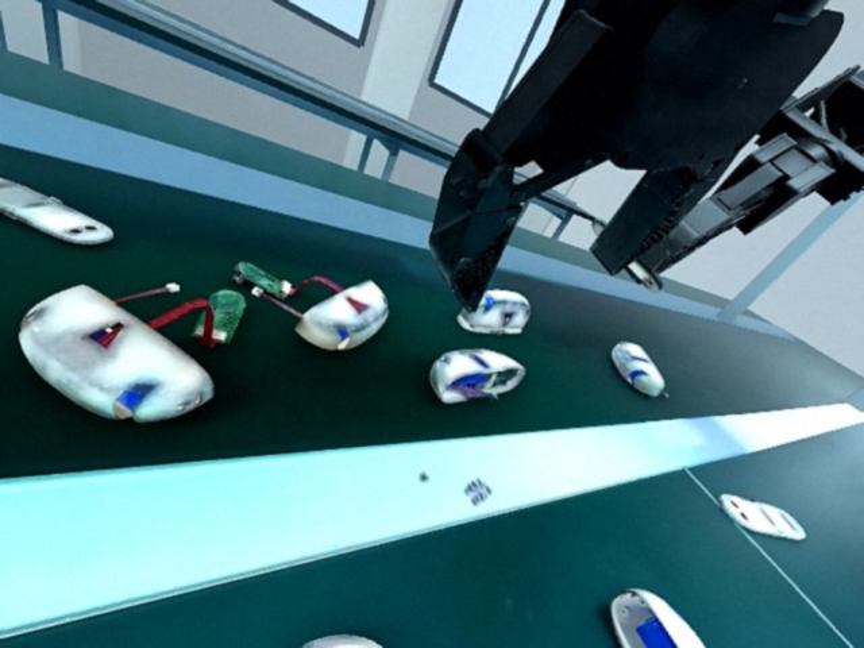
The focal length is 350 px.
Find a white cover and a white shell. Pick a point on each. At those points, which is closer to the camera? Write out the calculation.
White cover: at (768, 513), depth: about 32.8 cm
White shell: at (451, 367), depth: about 26.4 cm
Comparison: 26.4 < 32.8
Answer: white shell
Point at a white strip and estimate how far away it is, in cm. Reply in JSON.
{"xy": [267, 513], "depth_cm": 16.2}
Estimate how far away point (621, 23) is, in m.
0.117
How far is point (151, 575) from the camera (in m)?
0.130
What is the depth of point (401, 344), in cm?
30.8
